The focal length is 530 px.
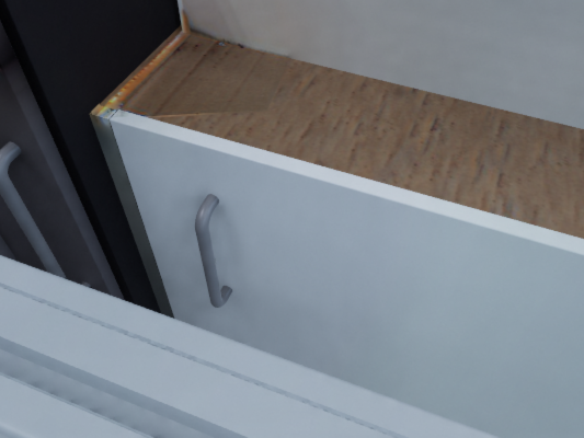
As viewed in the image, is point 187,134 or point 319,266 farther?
point 319,266

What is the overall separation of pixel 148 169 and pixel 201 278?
0.424ft

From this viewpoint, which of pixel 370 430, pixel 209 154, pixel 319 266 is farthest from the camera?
pixel 319 266

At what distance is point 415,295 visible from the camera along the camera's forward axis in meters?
0.367

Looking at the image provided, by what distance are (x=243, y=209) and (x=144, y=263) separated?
0.166 m

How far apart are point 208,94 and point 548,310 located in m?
0.264

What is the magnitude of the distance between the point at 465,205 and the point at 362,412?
0.209 m

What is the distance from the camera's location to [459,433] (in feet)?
0.393

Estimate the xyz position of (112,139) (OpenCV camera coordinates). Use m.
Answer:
(-0.125, -0.055, 0.369)

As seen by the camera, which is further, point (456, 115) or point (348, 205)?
point (456, 115)

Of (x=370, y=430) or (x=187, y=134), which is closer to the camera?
(x=370, y=430)

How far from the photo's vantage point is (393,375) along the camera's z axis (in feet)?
1.526

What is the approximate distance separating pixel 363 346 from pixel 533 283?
172mm

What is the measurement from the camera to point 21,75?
1.002 ft

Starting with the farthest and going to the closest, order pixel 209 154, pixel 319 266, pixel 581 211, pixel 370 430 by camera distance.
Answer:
pixel 319 266 → pixel 209 154 → pixel 581 211 → pixel 370 430

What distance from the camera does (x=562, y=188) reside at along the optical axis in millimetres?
315

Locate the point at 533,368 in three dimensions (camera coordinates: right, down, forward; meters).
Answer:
(0.172, 0.107, 0.378)

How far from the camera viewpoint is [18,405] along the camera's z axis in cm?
12.3

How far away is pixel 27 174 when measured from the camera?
0.370 meters

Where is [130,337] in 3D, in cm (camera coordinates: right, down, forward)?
(-4.1, 3.0, 13.4)

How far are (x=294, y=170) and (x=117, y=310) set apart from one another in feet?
0.647

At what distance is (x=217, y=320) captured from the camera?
0.520m

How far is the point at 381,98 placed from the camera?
14.58 inches
